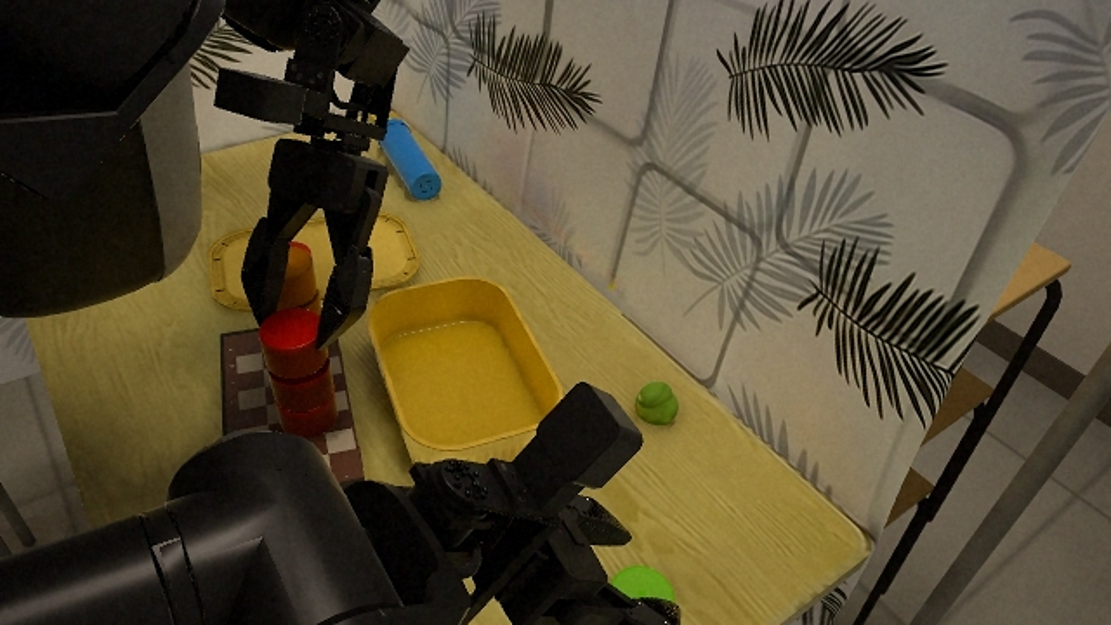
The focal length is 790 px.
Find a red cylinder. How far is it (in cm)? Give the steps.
Location: (292, 335)
Opposite edges: (284, 309), (301, 376)
Size in pixels = √((301 - 284)² + (376 - 309)²) = 69 px
True size ≈ 6.3 cm
Depth = focal length · true size / size in pixels = 790 · 6.3 / 69 = 72.1 cm
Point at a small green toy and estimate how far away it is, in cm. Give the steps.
Location: (660, 396)
Opposite edges: (634, 403), (678, 403)
Size in pixels = 678 - 634 = 44 px
True size ≈ 4.7 cm
Depth = focal length · true size / size in pixels = 790 · 4.7 / 44 = 84.4 cm
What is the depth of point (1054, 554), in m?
1.640
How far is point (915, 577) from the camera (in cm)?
157.6
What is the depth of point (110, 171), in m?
0.431
